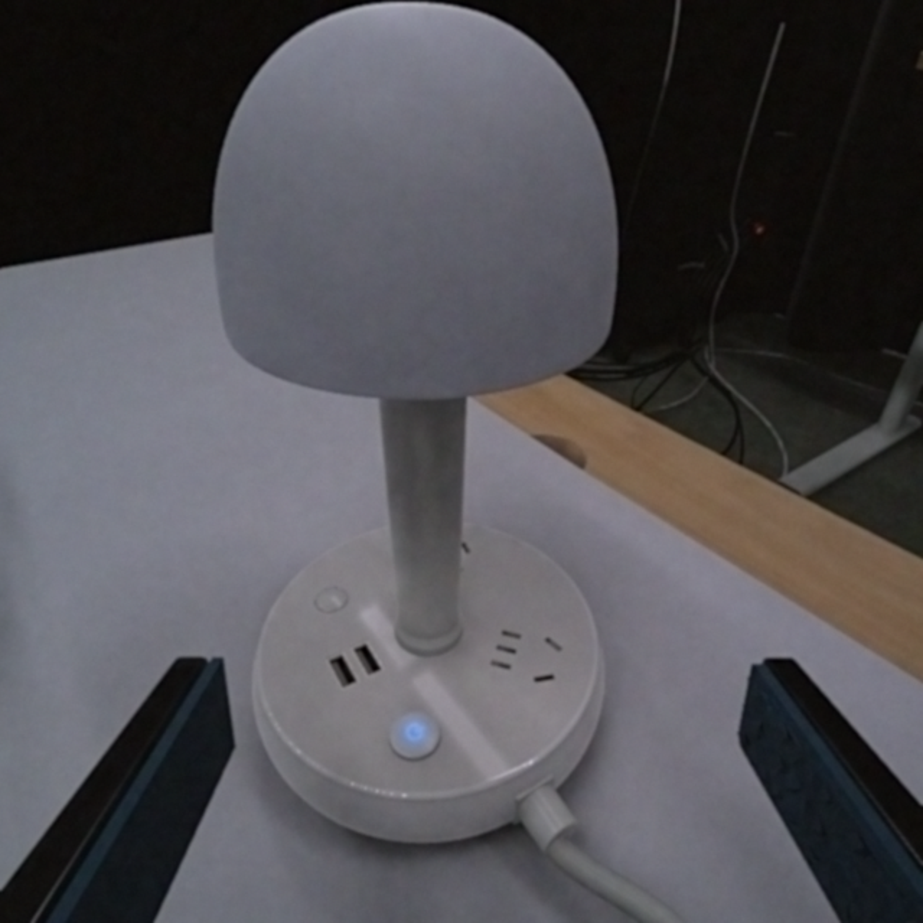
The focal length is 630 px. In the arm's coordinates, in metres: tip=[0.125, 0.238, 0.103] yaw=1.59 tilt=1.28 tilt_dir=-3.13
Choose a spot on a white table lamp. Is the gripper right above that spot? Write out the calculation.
White table lamp: at (392, 697)
Where the gripper would land: (479, 910)
Error right in the image: about -0.024 m
Error up in the image: about 0.045 m
Image right, in the arm's axes = (cos(yaw), sin(yaw)) = (cos(1.59), sin(1.59)) = (-0.019, 1.000)
Image up, in the arm's axes = (-sin(yaw), cos(yaw)) = (-1.000, -0.019)
Move = error right * image right + error up * image up = -0.024 * (-0.019, 1.000) + 0.045 * (-1.000, -0.019) = (-0.045, -0.025) m
Goal = tip + move = (0.125, 0.238) + (-0.045, -0.025) = (0.080, 0.213) m
Length of the move = sqrt((-0.045)^2 + (-0.025)^2) = 0.051 m
Lined up (within 0.02 m)? 0.051 >= 0.02, so no
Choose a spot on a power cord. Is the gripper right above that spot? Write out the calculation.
Power cord: at (645, 903)
Where the gripper would land: (479, 910)
Error right in the image: about 0.041 m
Error up in the image: about -0.005 m
Image right, in the arm's axes = (cos(yaw), sin(yaw)) = (cos(1.59), sin(1.59)) = (-0.019, 1.000)
Image up, in the arm's axes = (-sin(yaw), cos(yaw)) = (-1.000, -0.019)
Move = error right * image right + error up * image up = 0.041 * (-0.019, 1.000) + (-0.005) * (-1.000, -0.019) = (0.004, 0.041) m
Goal = tip + move = (0.125, 0.238) + (0.004, 0.041) = (0.129, 0.279) m
Length of the move = sqrt(0.004^2 + 0.041^2) = 0.041 m
Lined up (within 0.02 m)? 0.041 >= 0.02, so no
